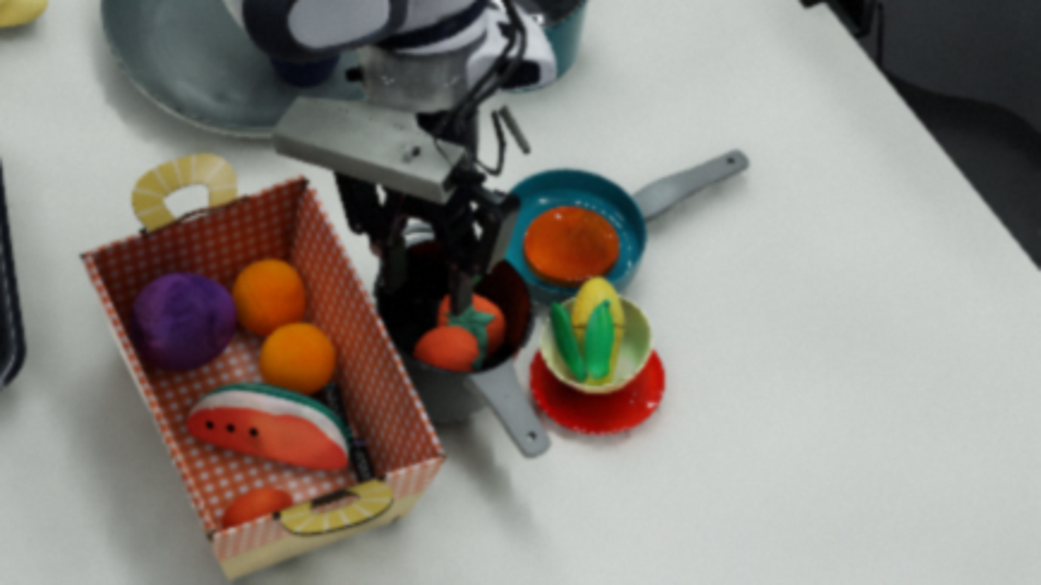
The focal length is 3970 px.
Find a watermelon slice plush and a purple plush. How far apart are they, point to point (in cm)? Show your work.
Watermelon slice plush: at (325, 439), depth: about 283.2 cm
Purple plush: at (188, 315), depth: about 283.5 cm
Offset in the image plane: about 13.2 cm
Depth offset = 283.5 - 283.2 = 0.3 cm
Distance = sqrt(offset in the image plane^2 + depth offset^2) = sqrt(13.2^2 + 0.3^2) = 13.2 cm
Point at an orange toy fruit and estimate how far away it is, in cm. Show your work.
Position in the image: (265, 288)
Edge pixels: (259, 261), (277, 328)
Size in pixels = sqrt((277 - 259)^2 + (328 - 261)^2) = 69 px
Actual size: about 5.1 cm
Depth = focal length * actual size / size in pixels = 3970 * 5.1 / 69 = 293.4 cm
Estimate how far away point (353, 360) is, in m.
2.86
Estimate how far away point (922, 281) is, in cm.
295.8
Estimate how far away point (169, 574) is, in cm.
280.6
